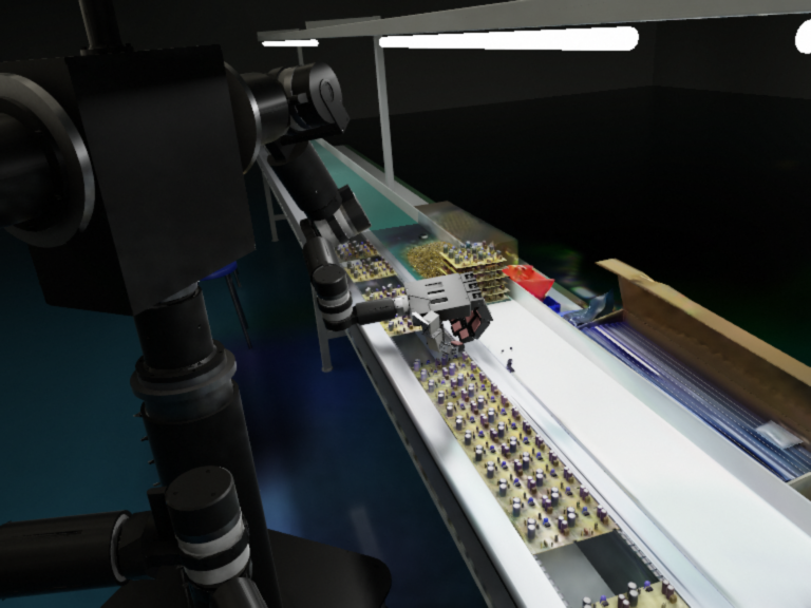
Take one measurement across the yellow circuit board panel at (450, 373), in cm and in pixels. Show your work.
Real size ~ 13.3 cm
Edges: (419, 381), (477, 367)
Size in pixels = sqrt((477 - 419)**2 + (381 - 367)**2) = 60 px
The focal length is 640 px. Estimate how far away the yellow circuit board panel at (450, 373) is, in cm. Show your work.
Distance from the camera = focal length * real size / size in pixels = 640 * 13.3 / 60 = 141.9 cm
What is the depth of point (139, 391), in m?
1.060
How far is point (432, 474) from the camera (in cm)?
118.7
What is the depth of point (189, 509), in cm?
63.4
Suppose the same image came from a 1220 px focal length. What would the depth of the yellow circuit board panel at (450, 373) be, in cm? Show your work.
Distance from the camera = focal length * real size / size in pixels = 1220 * 13.3 / 60 = 270.4 cm
